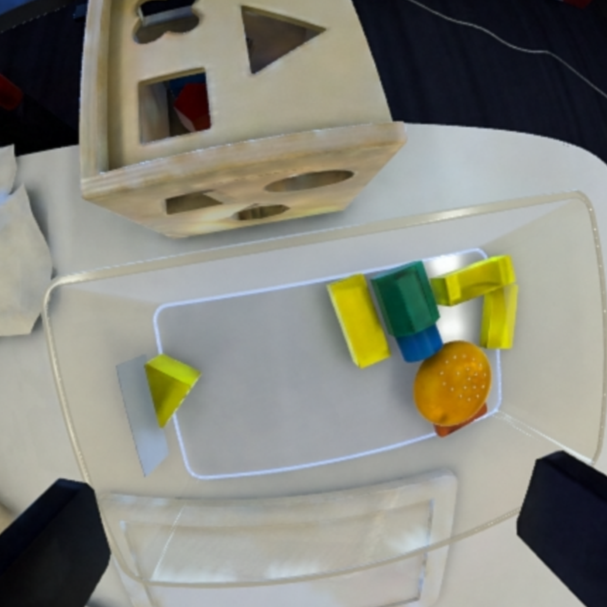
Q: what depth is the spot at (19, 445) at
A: 263 mm
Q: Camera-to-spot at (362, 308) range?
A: 254 mm
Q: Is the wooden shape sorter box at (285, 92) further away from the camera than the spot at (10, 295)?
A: Nope
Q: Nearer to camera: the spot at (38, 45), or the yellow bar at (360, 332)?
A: The yellow bar at (360, 332)
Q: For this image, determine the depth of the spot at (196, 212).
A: 190 mm
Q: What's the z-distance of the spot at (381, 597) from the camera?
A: 299 mm
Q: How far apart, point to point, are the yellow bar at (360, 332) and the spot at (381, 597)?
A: 313 mm
